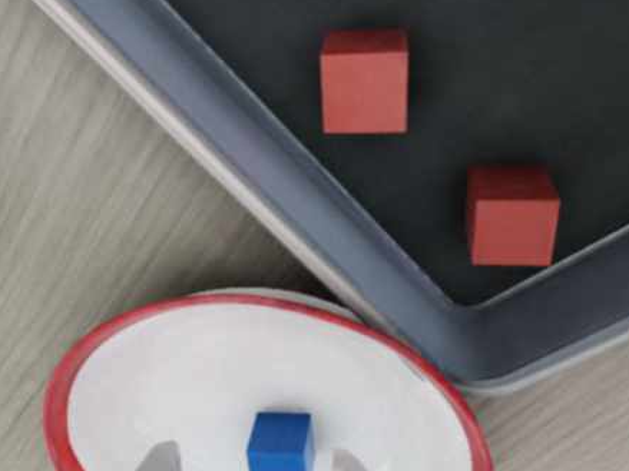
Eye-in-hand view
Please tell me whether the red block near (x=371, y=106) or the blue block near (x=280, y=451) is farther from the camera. It's the blue block.
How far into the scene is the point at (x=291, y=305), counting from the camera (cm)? It's roughly 16.5 centimetres from the lens.
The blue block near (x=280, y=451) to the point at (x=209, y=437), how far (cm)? Looks like 3.8 centimetres.
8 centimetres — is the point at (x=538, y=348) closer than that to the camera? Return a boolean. False
